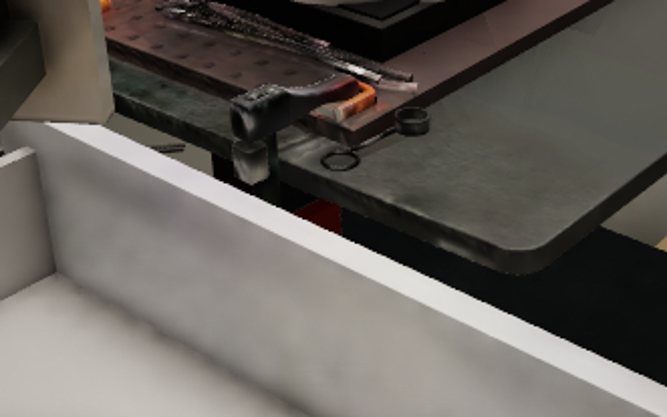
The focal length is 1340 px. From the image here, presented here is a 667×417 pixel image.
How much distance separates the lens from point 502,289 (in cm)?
135.3

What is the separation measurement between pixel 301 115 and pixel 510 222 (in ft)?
0.50

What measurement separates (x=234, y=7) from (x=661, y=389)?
1.695ft

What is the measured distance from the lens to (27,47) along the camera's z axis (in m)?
0.60

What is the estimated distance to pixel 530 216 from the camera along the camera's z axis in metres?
0.75

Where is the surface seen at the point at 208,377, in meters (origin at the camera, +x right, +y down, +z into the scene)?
(-0.072, 0.098, 0.778)

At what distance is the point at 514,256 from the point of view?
72.7 centimetres

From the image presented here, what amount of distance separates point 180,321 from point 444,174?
0.589ft

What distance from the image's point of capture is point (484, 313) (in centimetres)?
62.9

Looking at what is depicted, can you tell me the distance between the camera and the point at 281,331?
2.394 feet

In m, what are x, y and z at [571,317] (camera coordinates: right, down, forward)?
(0.234, 0.107, 1.307)

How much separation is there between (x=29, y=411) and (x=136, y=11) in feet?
1.17

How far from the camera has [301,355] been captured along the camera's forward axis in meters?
0.73

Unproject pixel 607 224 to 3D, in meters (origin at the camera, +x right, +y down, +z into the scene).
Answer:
(0.477, 0.028, 2.315)

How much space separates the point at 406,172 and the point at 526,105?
0.12 m

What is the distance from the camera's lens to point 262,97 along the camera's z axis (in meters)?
0.79

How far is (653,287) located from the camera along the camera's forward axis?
1.35m

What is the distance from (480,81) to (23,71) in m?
0.39
